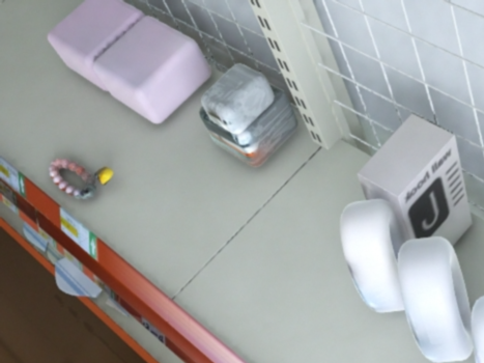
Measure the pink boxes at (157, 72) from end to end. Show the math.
Real size ≈ 13.5 cm
Opposite edges: (122, 35), (184, 100)
Apparent size = √((184 - 122)² + (100 - 35)²) = 90 px
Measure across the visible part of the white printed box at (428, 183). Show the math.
Real size ≈ 9.5 cm
Opposite edges: (397, 217), (458, 151)
Apparent size = √((458 - 397)² + (217 - 151)²) = 90 px
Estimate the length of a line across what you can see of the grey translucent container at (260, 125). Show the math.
Real size ≈ 11.8 cm
Opposite edges: (214, 141), (295, 114)
Apparent size = √((295 - 214)² + (141 - 114)²) = 85 px
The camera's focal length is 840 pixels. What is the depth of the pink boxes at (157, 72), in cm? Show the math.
Depth = focal length × real size / apparent size = 840 × 13.5 / 90 = 126.0 cm
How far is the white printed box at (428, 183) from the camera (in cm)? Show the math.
Depth = focal length × real size / apparent size = 840 × 9.5 / 90 = 88.7 cm
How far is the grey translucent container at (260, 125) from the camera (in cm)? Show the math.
Depth = focal length × real size / apparent size = 840 × 11.8 / 85 = 116.6 cm
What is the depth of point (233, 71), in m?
1.055
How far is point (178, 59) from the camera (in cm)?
117.6
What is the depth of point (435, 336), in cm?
79.0
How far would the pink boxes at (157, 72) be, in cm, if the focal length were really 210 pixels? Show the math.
Depth = focal length × real size / apparent size = 210 × 13.5 / 90 = 31.5 cm
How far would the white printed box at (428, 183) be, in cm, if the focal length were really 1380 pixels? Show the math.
Depth = focal length × real size / apparent size = 1380 × 9.5 / 90 = 145.7 cm
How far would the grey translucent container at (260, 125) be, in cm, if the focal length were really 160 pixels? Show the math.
Depth = focal length × real size / apparent size = 160 × 11.8 / 85 = 22.2 cm
